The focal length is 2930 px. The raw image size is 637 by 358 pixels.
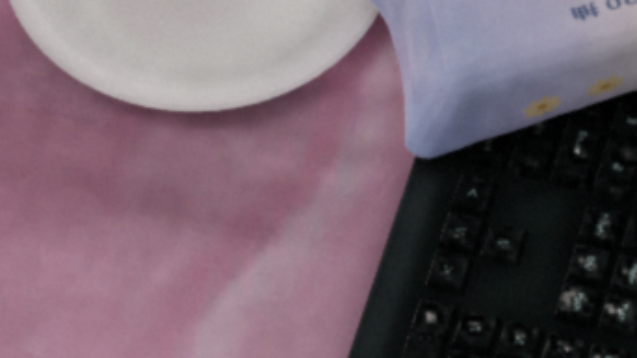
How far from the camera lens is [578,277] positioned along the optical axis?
1.242 meters

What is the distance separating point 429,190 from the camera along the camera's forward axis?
4.175 feet

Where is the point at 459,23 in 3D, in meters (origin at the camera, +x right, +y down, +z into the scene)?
(0.059, -0.065, 1.236)

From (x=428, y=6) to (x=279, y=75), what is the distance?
0.084m

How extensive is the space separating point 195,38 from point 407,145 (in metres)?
0.121

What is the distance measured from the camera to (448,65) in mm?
1227

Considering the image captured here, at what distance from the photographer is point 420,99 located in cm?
124.9

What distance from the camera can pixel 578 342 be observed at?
4.020ft

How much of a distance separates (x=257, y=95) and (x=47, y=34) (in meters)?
0.099

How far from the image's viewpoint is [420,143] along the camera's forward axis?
1.259 m

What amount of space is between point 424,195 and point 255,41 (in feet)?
0.373

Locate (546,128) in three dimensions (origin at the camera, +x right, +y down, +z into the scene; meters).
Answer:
(0.099, -0.022, 1.279)

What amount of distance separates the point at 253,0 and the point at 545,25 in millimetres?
160

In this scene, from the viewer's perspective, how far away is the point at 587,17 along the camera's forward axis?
1.235 metres

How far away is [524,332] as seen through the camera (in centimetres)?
122.9

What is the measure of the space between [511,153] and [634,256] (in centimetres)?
7.3

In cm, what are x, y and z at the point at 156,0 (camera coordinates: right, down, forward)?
(-7.4, -8.1, 133.4)

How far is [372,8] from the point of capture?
130.8 cm
